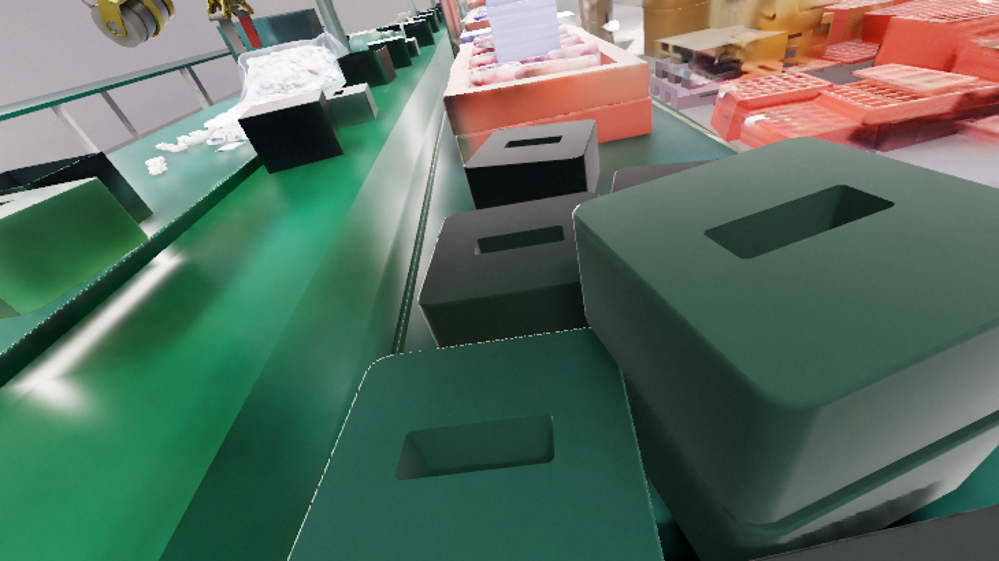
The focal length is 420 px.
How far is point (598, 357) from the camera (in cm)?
16.0
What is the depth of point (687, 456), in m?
0.12
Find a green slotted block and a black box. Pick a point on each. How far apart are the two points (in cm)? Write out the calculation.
Green slotted block: at (735, 322), depth ≈ 9.2 cm
Black box: at (299, 122), depth ≈ 59.3 cm
Difference in the image plane ≈ 49.8 cm
Depth difference = 59.3 − 9.2 = 50.1 cm
Straight-line distance = √(difference in the image plane² + depth difference²) = √(49.8² + 50.1²) = 70.6 cm
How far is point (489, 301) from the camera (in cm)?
20.4
